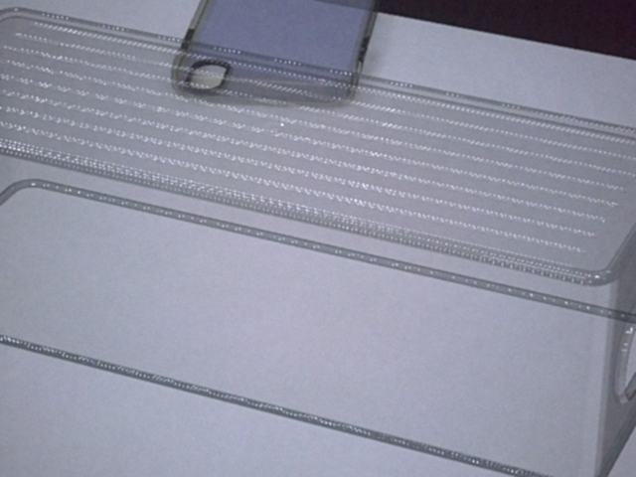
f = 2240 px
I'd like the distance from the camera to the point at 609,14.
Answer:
2.07 m
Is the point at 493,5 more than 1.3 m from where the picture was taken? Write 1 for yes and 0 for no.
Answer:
1
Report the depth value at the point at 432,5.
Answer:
2.14 m
